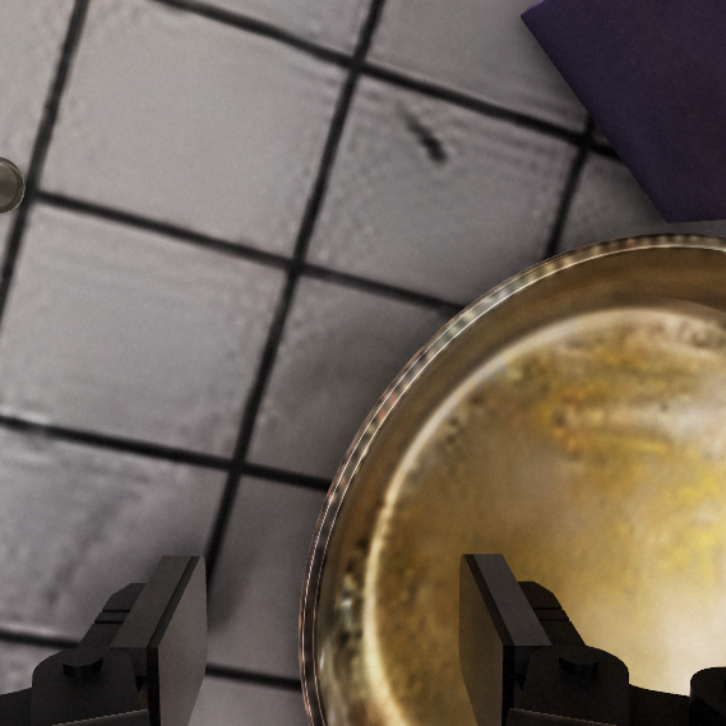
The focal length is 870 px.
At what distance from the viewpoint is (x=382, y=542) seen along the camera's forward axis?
6.62 inches

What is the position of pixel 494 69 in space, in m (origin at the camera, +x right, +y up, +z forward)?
(0.025, 0.056, 0.164)

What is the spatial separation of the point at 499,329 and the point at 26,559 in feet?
0.314

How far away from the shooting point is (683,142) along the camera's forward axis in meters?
0.153

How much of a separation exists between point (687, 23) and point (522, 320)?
0.059m

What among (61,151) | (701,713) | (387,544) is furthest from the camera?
(387,544)

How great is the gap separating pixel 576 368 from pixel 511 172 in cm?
4.1

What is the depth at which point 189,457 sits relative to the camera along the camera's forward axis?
6.21 inches

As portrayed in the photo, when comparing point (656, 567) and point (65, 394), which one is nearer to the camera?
point (65, 394)

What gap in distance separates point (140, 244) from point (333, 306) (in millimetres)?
37

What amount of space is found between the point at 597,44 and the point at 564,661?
0.338ft

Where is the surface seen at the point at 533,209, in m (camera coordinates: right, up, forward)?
(0.033, 0.030, 0.170)

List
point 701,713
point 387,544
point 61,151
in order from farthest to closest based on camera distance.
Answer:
point 387,544 → point 61,151 → point 701,713

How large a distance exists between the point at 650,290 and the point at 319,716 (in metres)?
0.102

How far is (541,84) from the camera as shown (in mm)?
167

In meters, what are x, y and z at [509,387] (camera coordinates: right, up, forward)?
(0.029, -0.005, 0.172)

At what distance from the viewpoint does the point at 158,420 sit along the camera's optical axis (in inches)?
6.13

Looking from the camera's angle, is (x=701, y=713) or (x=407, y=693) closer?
(x=701, y=713)

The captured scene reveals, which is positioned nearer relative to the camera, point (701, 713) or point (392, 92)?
point (701, 713)

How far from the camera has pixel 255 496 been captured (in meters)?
0.162

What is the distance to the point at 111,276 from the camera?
0.151 meters

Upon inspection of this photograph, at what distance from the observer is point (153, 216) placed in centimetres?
15.1

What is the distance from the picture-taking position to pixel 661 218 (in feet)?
0.581
